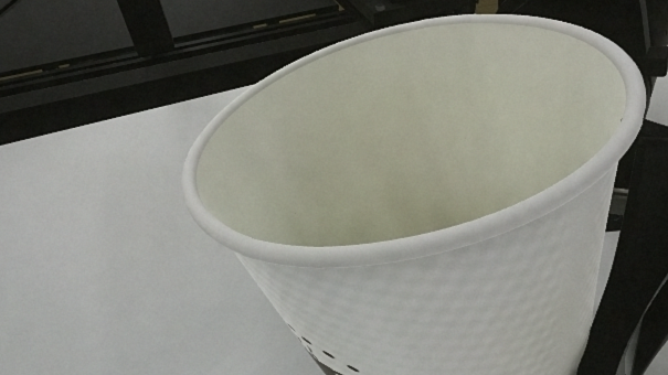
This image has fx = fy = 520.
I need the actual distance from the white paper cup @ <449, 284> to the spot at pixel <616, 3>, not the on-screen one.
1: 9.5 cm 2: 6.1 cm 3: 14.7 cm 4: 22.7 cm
3
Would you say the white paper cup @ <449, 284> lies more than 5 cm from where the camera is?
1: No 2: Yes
2
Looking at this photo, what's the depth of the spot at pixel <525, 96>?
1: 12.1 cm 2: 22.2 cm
1
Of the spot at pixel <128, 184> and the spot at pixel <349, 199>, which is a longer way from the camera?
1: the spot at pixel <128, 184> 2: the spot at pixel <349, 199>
1
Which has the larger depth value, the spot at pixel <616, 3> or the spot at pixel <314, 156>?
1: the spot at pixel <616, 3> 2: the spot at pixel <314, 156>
1
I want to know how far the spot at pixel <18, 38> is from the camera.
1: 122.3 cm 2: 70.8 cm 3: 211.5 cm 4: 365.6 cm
2
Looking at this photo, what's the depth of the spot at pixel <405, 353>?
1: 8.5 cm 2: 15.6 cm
1
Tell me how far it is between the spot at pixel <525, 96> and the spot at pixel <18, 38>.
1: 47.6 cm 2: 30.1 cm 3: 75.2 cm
3
